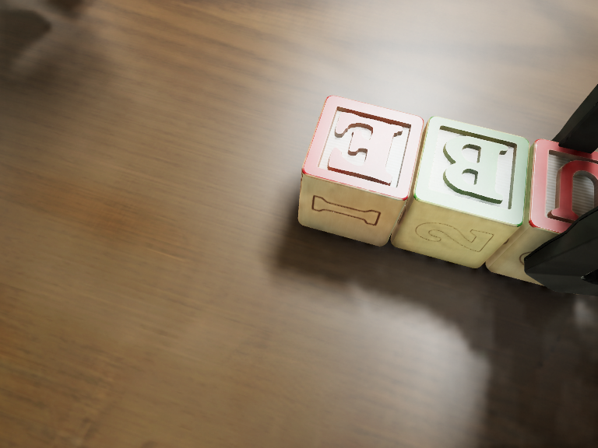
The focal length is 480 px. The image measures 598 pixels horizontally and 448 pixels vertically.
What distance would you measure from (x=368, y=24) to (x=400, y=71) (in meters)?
0.028

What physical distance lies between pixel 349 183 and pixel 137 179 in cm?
7.7

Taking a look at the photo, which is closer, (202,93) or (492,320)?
(492,320)

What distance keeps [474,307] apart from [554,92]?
9.9 cm

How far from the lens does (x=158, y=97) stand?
7.03 inches

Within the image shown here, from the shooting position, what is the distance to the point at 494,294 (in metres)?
0.148

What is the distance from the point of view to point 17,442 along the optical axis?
12.4 centimetres

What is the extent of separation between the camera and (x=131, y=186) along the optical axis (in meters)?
0.161

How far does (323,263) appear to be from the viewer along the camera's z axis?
0.150 metres

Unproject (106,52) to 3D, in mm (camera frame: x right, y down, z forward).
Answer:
(-76, -68, 188)

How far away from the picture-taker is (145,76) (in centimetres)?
18.3

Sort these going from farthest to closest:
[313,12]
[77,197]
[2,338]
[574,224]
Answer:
[313,12] → [77,197] → [2,338] → [574,224]

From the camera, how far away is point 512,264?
0.457ft

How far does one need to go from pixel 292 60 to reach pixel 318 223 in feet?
0.250

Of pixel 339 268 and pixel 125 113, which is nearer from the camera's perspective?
pixel 339 268

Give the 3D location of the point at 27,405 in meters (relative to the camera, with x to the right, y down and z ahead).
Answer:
(-0.073, 0.049, 0.128)

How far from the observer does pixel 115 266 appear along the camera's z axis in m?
0.147

